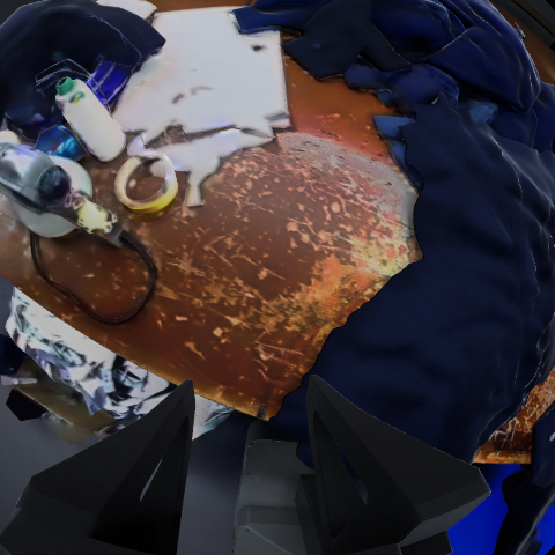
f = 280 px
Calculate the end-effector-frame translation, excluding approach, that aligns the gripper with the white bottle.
19.9 cm left, 16.7 cm up
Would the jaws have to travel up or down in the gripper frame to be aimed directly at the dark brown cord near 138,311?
Down
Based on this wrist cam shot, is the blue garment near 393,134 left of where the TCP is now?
No
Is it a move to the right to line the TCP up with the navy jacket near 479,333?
Yes
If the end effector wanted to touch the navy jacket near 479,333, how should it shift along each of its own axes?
27.6 cm right, 7.3 cm down, 12.8 cm forward
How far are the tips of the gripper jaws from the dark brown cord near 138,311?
Approximately 24.1 cm
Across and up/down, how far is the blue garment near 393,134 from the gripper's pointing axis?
21.5 cm right, 15.8 cm up
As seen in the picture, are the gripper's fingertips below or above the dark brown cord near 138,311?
Below
